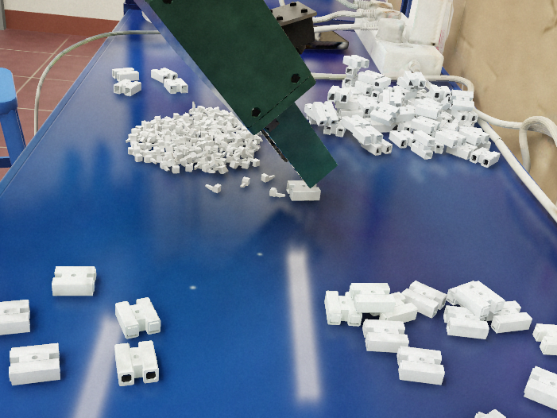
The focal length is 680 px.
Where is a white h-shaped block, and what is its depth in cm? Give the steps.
Pixel: (293, 188)
Edge pixels: (286, 190), (320, 190)
Apparent span = 320 − 286 = 34 px
Real span ≈ 2.4 cm
Depth = focal length × real span ÷ apparent span = 680 × 2.4 ÷ 34 = 48.0 cm
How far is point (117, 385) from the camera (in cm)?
30.2
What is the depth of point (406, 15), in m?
0.943
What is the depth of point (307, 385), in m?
0.315
